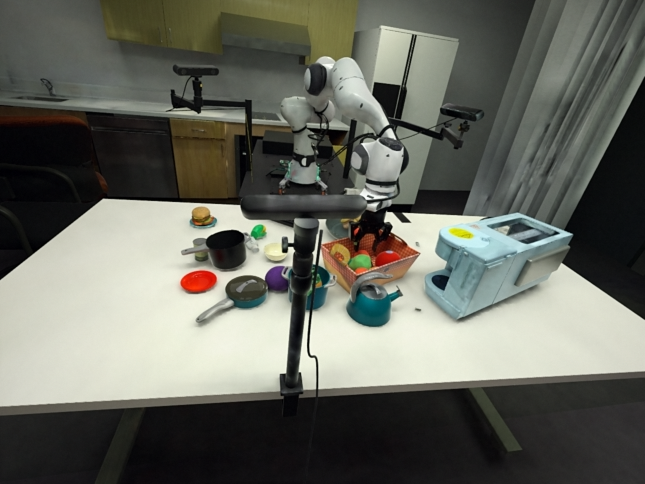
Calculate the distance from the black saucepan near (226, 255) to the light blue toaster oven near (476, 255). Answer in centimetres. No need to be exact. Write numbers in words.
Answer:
Sixty-eight centimetres.
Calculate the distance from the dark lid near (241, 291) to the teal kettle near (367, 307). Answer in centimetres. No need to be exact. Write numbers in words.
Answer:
Thirty-three centimetres.
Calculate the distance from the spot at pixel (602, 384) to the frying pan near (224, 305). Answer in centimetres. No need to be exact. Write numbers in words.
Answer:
Two hundred ten centimetres.
